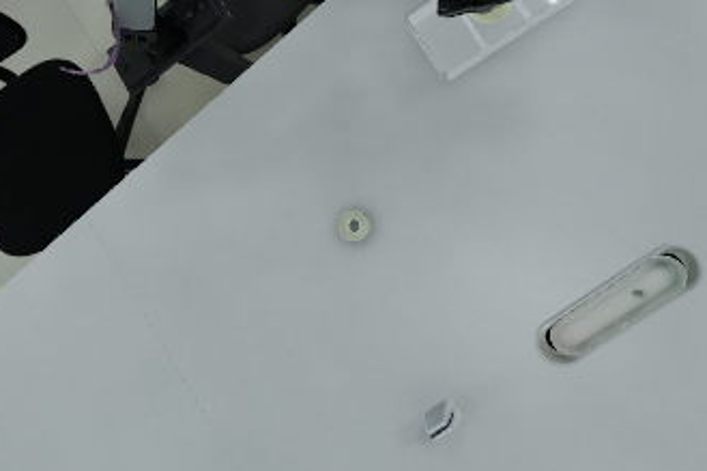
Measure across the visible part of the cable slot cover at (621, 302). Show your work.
True size ~ 19.4 cm
Opposite edges: (554, 347), (681, 264)
Apparent size = sqrt((681 - 554)**2 + (347 - 264)**2) = 152 px
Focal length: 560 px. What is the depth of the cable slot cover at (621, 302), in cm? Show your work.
Distance from the camera = focal length * true size / apparent size = 560 * 19.4 / 152 = 71.5 cm
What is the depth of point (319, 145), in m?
0.872
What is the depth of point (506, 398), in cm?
76.9
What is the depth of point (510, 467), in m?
0.763
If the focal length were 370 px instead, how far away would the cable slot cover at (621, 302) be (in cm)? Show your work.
Distance from the camera = focal length * true size / apparent size = 370 * 19.4 / 152 = 47.2 cm
